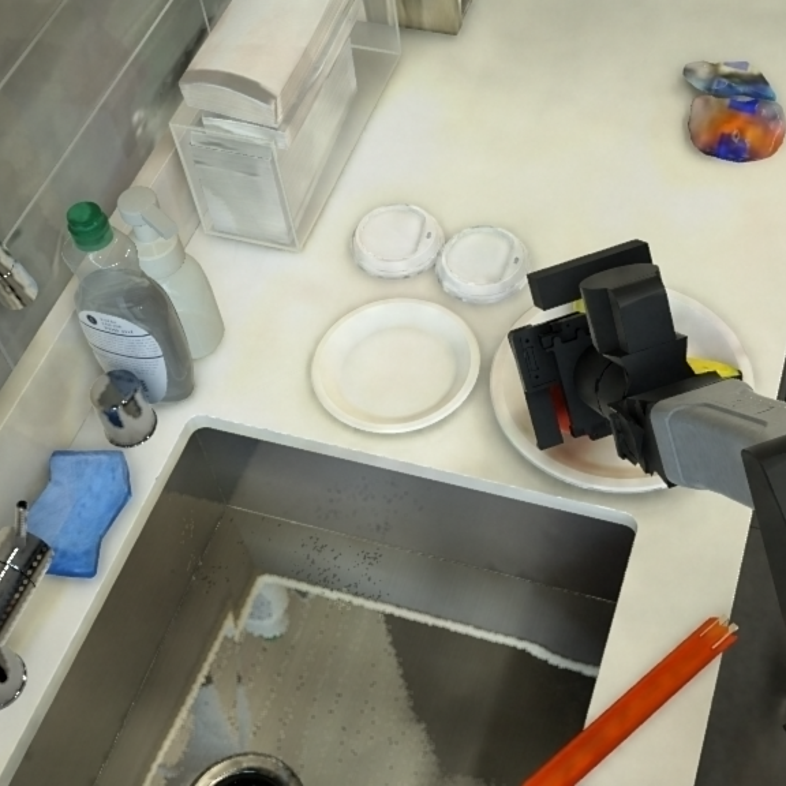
> How far does the small snack packet at (x=762, y=120) sit from the clear dispenser at (x=306, y=173) (metres)?
0.47 meters
> The small snack packet — how wide is it in reality (metres)?
0.10 meters
> closer to camera: the blue sponge or the tall faucet spout?
The tall faucet spout
> Width across the white cup lid at (x=386, y=243), please. Report lengths in metres.
0.09 meters
